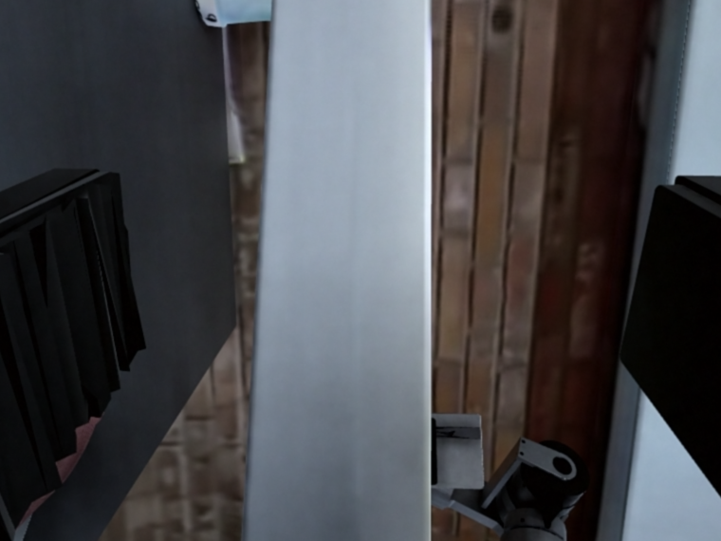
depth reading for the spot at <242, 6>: 75.8 centimetres
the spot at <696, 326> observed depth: 6.6 centimetres
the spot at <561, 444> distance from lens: 73.9 centimetres
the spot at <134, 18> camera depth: 56.2 centimetres
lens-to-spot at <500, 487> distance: 74.9 centimetres
